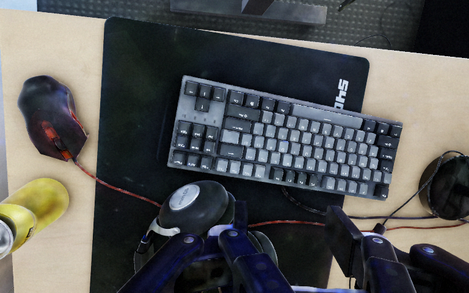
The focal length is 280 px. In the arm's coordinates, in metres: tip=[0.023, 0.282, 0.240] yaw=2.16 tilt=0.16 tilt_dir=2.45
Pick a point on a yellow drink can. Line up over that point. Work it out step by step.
Yellow drink can: pixel (33, 213)
Spot straight below the gripper: (231, 147)
Gap right in the picture: about -0.247 m
Gap up in the picture: about -0.082 m
Picture right, in the arm's axes = (cos(yaw), sin(yaw)) = (cos(2.16), sin(2.16)) = (-0.556, 0.831)
Picture up, in the arm's axes = (-sin(yaw), cos(yaw)) = (-0.831, -0.556)
Move = gap right * picture right + gap up * picture up = -0.247 * (-0.556, 0.831) + (-0.082) * (-0.831, -0.556) = (0.205, -0.160) m
New position = tip + move = (0.023, 0.282) + (0.205, -0.160) = (0.228, 0.122) m
Distance to move = sqrt(0.205^2 + (-0.160)^2) = 0.260 m
Lined up before the move (within 0.02 m)? 0.260 >= 0.02, so no
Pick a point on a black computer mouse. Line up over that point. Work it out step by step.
Black computer mouse: pixel (42, 101)
Spot straight below the gripper: (231, 147)
Gap right in the picture: about -0.249 m
Gap up in the picture: about 0.054 m
Picture right, in the arm's axes = (cos(yaw), sin(yaw)) = (cos(2.16), sin(2.16)) = (-0.556, 0.831)
Picture up, in the arm's axes = (-sin(yaw), cos(yaw)) = (-0.831, -0.556)
Move = gap right * picture right + gap up * picture up = -0.249 * (-0.556, 0.831) + 0.054 * (-0.831, -0.556) = (0.094, -0.237) m
New position = tip + move = (0.023, 0.282) + (0.094, -0.237) = (0.117, 0.045) m
Distance to move = sqrt(0.094^2 + (-0.237)^2) = 0.255 m
Lined up before the move (within 0.02 m)? 0.255 >= 0.02, so no
